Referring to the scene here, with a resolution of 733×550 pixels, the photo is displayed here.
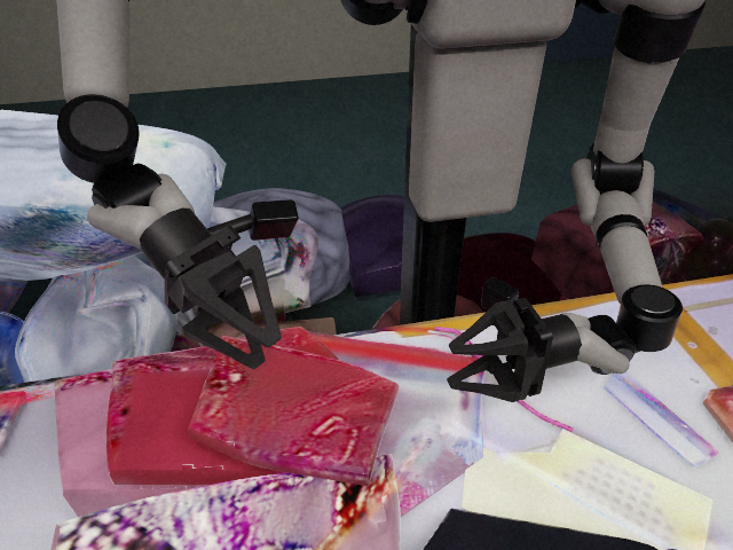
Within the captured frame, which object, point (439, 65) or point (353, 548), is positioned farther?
point (439, 65)

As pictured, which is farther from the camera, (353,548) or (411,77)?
(411,77)

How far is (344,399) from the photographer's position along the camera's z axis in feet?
1.912

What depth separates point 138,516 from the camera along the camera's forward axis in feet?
1.633

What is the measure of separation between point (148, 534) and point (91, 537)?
53mm

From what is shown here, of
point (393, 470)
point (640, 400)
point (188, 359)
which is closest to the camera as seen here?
point (393, 470)

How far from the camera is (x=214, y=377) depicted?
59.6cm

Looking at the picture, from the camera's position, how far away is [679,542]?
57.6 centimetres

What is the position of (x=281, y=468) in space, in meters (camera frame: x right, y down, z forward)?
(-0.084, 0.189, 0.528)

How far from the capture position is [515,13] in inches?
25.85

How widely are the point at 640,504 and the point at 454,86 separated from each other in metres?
0.563

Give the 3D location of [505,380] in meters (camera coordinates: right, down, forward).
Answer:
(0.162, 0.123, 0.626)

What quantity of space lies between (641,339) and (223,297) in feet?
1.563

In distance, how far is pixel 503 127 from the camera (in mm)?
786

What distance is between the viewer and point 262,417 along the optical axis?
55.4 centimetres

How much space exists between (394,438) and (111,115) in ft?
1.572

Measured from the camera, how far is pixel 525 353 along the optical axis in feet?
1.874
